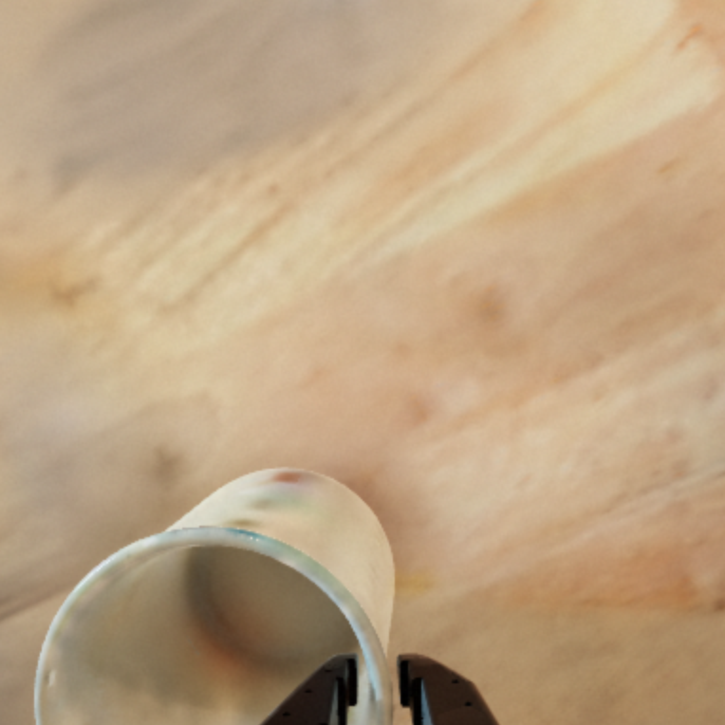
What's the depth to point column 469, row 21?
about 29.5cm

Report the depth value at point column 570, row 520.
about 29.5cm

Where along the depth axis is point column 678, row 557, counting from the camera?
about 29.1cm

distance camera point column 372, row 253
about 30.1cm

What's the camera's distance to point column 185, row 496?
about 31.3cm

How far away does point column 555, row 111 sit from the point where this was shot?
about 29.2cm

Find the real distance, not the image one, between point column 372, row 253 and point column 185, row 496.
about 11.4cm

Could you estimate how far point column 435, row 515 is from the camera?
about 30.1cm

